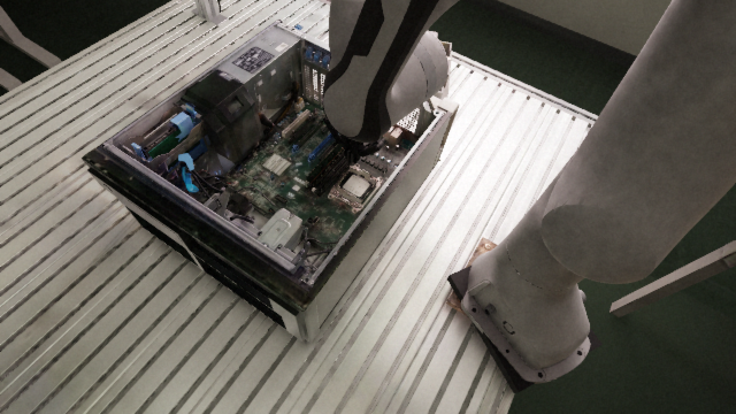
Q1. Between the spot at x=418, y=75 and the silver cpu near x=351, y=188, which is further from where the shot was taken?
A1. Probably the silver cpu near x=351, y=188.

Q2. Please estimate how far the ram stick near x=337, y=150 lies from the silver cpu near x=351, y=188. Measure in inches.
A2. Close to 3.7 inches.

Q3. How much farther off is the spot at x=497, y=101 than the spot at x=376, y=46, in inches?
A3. That's about 23.1 inches.

